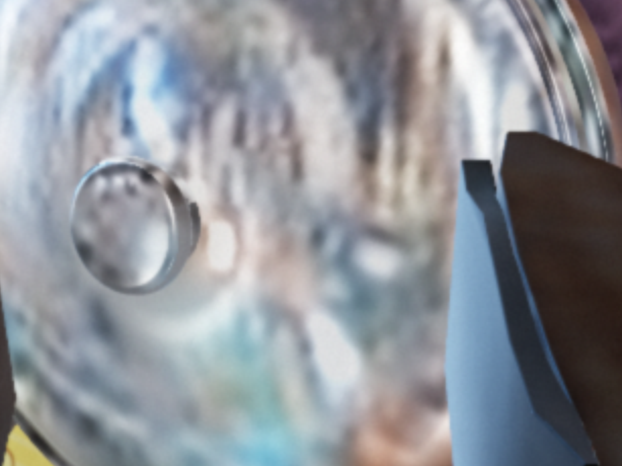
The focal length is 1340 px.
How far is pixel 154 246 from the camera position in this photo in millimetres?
153

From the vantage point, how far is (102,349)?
0.17m

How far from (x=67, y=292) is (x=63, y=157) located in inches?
0.70

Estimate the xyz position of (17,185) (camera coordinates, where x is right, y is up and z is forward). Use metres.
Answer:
(-0.038, 0.006, 0.174)

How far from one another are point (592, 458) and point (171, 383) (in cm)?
10.8

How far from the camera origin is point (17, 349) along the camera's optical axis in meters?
0.18

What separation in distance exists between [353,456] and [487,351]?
0.08 m

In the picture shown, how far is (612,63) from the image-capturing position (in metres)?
0.18

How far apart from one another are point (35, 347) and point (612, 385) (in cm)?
12.2

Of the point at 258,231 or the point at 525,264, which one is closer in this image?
the point at 525,264

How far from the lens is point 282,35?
15.2cm

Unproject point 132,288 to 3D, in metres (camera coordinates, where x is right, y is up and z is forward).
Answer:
(-0.021, -0.007, 0.156)

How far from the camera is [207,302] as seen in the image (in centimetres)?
16.0

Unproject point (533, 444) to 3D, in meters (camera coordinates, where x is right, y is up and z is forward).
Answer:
(0.011, -0.011, 0.069)

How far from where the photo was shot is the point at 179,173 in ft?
0.52

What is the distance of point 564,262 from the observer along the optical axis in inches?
3.18

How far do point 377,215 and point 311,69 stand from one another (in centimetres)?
1.8

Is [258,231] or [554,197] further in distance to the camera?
[258,231]

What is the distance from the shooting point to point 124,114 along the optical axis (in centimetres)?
16.1
